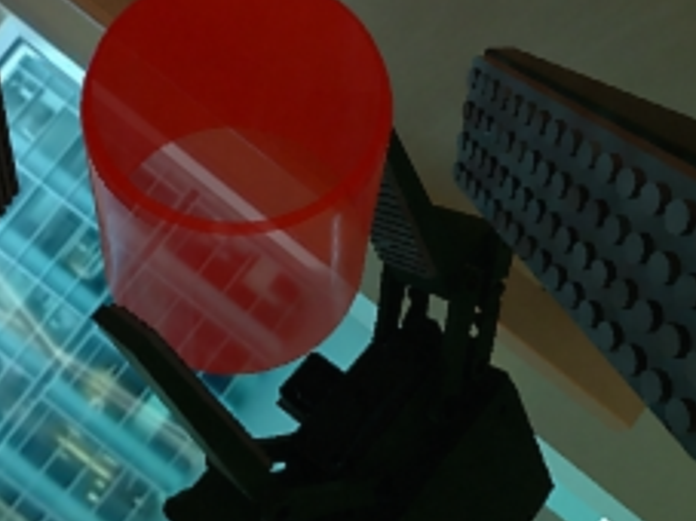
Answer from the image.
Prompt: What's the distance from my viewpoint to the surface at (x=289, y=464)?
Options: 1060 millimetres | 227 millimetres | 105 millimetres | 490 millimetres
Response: 227 millimetres

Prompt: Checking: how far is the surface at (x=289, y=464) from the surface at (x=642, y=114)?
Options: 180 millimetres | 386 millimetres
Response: 180 millimetres

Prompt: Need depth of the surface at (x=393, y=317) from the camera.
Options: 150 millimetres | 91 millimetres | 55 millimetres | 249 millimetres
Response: 249 millimetres

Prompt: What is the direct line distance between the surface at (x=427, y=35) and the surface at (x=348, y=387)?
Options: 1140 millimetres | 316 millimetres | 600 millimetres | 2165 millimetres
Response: 316 millimetres

